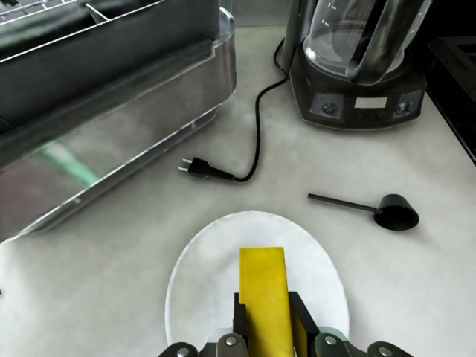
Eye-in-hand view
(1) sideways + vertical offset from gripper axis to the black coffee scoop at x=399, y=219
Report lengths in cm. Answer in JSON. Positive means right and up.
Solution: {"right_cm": 14.9, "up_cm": 4.4}
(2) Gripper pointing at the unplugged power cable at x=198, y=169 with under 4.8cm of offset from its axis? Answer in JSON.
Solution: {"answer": false}
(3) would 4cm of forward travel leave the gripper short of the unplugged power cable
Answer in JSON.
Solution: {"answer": true}
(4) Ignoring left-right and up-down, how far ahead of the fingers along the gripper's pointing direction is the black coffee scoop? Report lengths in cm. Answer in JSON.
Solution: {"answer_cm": 8.1}
